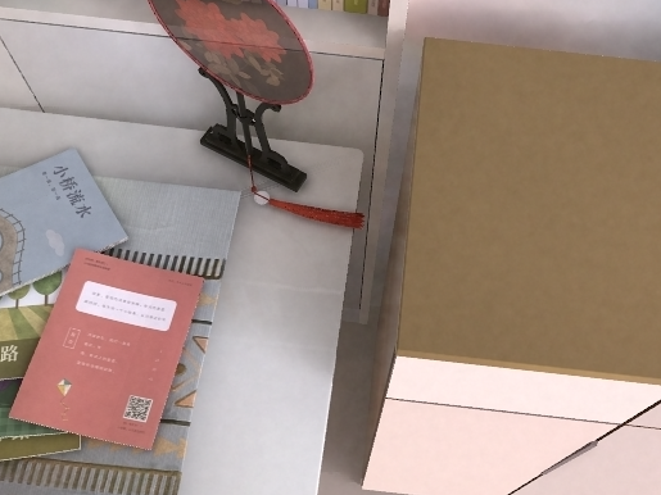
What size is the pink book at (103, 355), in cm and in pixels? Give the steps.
Actual size ≈ 22.4 cm
Edge pixels: (79, 434), (133, 262)
Apparent size = √((133 − 79)² + (434 − 262)²) = 180 px
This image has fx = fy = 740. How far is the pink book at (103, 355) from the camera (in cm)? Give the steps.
Depth = focal length × actual size ÷ apparent size = 740 × 22.4 ÷ 180 = 92.1 cm
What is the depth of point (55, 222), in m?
0.97
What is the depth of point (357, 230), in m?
1.31
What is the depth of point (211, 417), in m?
0.89
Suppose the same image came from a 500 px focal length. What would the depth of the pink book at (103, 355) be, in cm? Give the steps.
Depth = focal length × actual size ÷ apparent size = 500 × 22.4 ÷ 180 = 62.2 cm
